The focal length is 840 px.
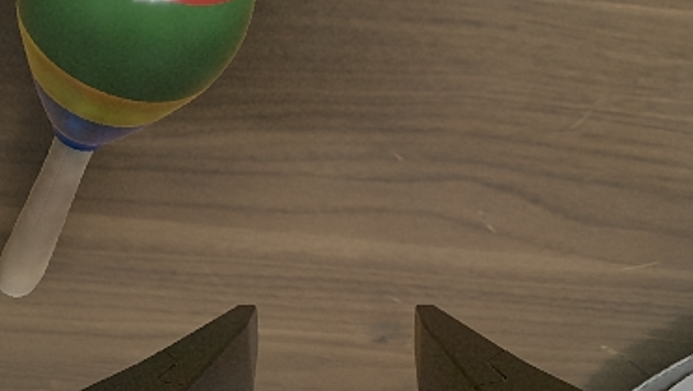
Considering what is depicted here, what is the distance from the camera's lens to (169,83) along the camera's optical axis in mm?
203

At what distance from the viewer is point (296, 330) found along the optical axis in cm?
34.9

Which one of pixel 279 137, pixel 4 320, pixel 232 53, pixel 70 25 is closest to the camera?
pixel 70 25

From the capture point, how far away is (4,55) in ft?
0.861

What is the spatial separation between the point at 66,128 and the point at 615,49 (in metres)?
0.162

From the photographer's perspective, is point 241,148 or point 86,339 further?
point 86,339

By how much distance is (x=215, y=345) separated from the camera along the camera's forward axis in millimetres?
151

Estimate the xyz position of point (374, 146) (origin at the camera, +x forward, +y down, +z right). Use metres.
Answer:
(0.282, -0.016, 0.009)

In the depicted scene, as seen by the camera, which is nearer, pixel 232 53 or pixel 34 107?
pixel 232 53

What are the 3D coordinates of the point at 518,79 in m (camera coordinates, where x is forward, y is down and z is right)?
(0.262, -0.036, 0.053)

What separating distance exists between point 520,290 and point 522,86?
3.80 inches

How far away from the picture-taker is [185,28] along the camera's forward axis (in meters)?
0.192

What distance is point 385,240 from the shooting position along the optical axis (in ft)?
1.024

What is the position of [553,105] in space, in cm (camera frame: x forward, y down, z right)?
(26.8, -2.9, 6.6)

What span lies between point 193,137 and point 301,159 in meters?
0.037

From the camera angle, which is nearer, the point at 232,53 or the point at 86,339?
the point at 232,53

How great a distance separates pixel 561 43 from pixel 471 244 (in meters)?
0.088

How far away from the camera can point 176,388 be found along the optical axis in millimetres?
128

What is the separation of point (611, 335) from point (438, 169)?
0.116 m

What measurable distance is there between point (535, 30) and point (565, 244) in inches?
3.66

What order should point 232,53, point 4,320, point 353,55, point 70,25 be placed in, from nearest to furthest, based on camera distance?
point 70,25 < point 232,53 < point 353,55 < point 4,320

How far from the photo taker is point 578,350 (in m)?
0.352

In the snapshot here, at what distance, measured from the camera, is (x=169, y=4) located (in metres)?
0.187
